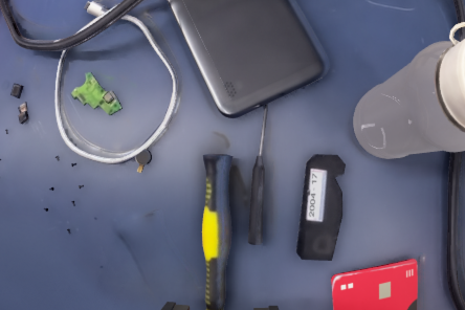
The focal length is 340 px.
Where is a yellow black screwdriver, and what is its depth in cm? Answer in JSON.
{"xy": [211, 228], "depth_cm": 17.8}
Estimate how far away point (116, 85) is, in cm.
20.8
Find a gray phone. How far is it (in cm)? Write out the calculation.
Position in the image: (240, 44)
Opposite edges: (190, 53), (296, 0)
Size in pixels = √((296 - 190)² + (53 - 0)²) = 119 px
Actual size ≈ 7.6 cm
Distance from the camera = focal length · actual size / size in pixels = 340 · 7.6 / 119 = 21.7 cm
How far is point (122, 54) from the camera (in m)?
0.212
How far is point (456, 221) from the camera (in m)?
0.180
